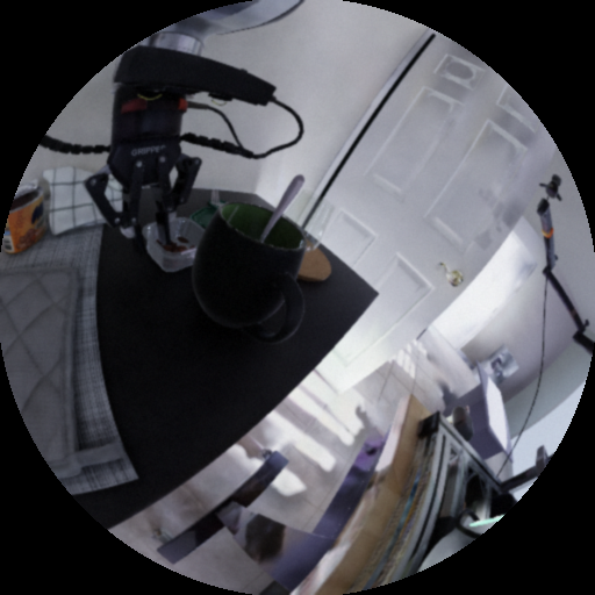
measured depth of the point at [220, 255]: 14.8 cm
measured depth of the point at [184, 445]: 10.9 cm
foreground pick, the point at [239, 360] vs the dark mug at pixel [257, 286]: the dark mug at pixel [257, 286]
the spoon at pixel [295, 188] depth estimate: 20.2 cm
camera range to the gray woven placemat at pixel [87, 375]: 9.4 cm
